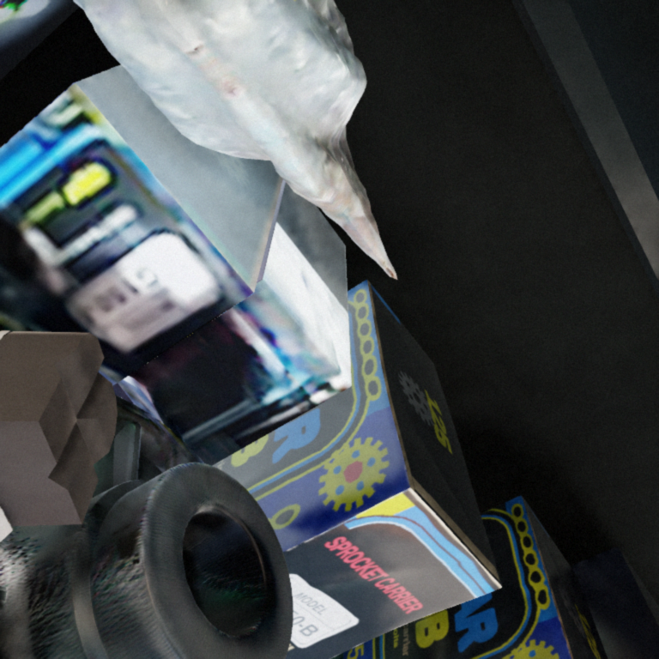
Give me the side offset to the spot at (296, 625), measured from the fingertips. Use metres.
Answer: Left: 0.024 meters
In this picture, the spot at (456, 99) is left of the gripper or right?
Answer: Right
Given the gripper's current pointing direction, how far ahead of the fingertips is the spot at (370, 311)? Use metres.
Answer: About 0.188 meters
